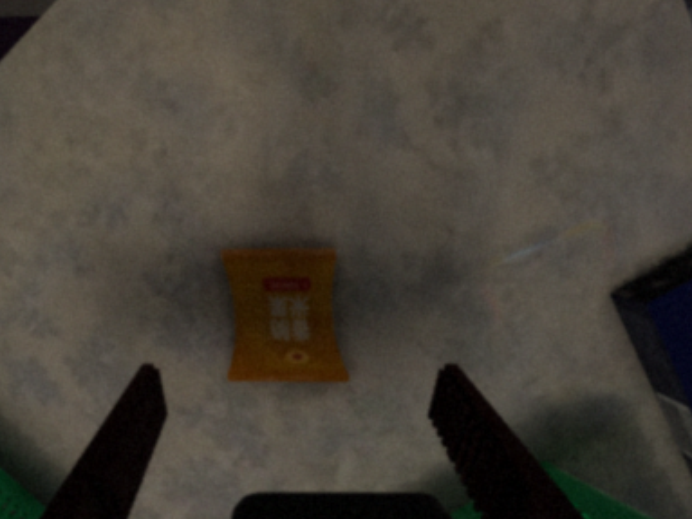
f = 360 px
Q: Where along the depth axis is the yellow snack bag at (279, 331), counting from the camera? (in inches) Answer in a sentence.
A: Relative to the camera, the yellow snack bag at (279, 331) sits at a depth of 7.4 in.
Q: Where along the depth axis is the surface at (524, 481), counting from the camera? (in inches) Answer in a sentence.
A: Relative to the camera, the surface at (524, 481) sits at a depth of 3.4 in.
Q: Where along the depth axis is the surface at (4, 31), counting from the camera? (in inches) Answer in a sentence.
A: Relative to the camera, the surface at (4, 31) sits at a depth of 19.6 in.
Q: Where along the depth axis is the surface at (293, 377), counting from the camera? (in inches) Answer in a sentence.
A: Relative to the camera, the surface at (293, 377) sits at a depth of 8.0 in.
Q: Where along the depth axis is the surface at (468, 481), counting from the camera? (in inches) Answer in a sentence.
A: Relative to the camera, the surface at (468, 481) sits at a depth of 4.1 in.
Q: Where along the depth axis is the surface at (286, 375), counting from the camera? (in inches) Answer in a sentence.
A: Relative to the camera, the surface at (286, 375) sits at a depth of 8.0 in.
